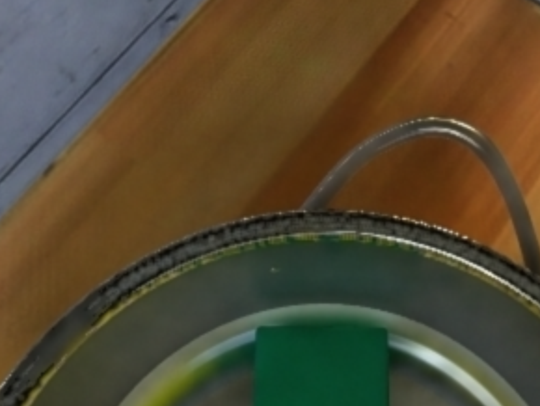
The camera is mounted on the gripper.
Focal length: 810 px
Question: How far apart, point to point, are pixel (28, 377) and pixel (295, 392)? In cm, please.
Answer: 5.6cm

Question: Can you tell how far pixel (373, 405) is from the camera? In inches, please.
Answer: 6.8in

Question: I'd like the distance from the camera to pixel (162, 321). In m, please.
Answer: 0.173m

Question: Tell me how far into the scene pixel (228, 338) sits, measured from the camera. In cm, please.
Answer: 20.4cm

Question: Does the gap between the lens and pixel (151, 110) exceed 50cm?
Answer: no

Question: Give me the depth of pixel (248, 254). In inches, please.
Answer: 6.2in

